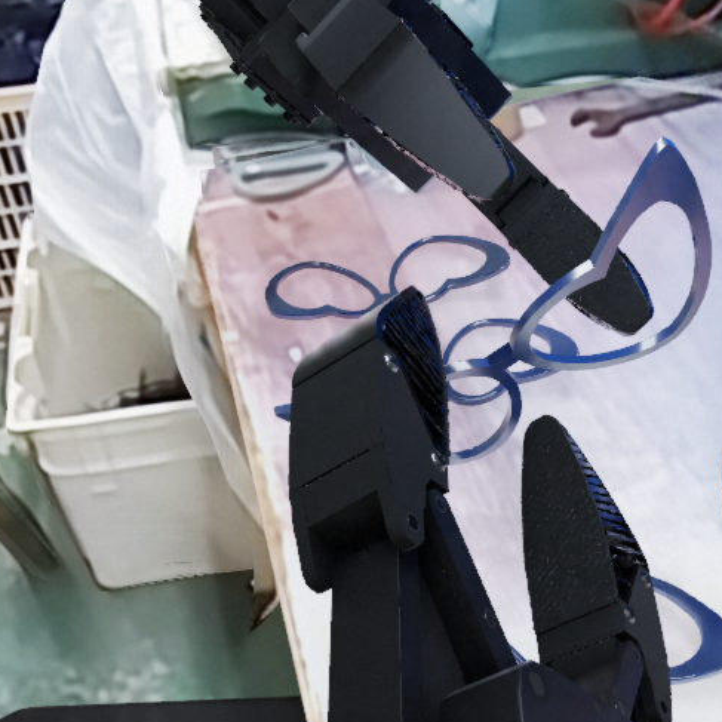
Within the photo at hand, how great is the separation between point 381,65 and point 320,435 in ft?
0.354

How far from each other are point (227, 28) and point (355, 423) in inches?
11.40

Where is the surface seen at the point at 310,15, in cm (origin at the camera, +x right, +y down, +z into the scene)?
(-1.7, -11.5, 33.6)

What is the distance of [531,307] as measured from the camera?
0.266 meters

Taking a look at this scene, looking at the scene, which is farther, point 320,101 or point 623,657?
point 320,101

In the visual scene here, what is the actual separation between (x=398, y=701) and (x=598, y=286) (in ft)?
0.622

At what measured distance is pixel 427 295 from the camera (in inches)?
22.52

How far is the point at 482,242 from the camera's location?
0.588 metres

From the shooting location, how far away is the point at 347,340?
0.241 meters

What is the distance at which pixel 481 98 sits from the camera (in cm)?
38.4

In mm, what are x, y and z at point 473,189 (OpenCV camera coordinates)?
(29, -45, 265)

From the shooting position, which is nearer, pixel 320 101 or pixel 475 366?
pixel 475 366

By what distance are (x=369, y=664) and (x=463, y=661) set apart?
27 mm

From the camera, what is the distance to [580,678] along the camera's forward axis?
0.261m

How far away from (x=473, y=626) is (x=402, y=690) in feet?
0.095

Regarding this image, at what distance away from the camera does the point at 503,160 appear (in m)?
0.263

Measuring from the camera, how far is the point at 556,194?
1.211ft

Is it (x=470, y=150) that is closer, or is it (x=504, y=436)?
(x=470, y=150)

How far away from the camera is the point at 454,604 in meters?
0.213

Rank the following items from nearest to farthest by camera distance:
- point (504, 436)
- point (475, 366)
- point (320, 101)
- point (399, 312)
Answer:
point (399, 312), point (475, 366), point (504, 436), point (320, 101)

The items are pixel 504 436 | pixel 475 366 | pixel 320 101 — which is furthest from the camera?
pixel 320 101

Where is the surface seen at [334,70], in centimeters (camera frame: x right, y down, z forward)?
(-0.8, -8.2, 28.7)

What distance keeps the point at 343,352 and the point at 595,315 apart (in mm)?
126
